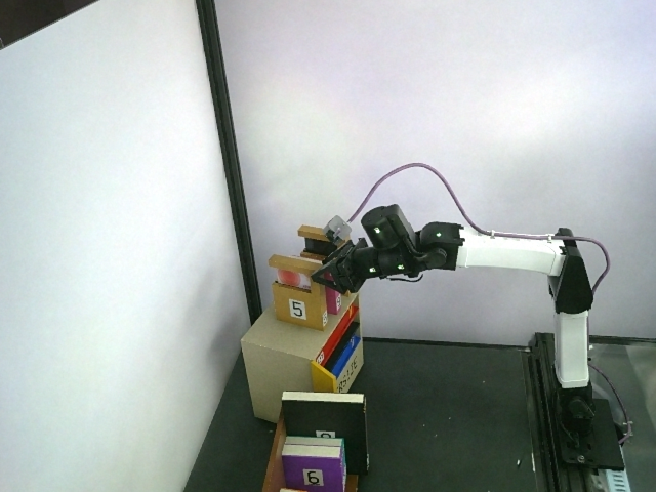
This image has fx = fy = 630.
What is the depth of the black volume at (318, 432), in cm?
122.8
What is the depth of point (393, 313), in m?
1.65
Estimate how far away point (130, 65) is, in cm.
101.9
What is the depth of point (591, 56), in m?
1.22
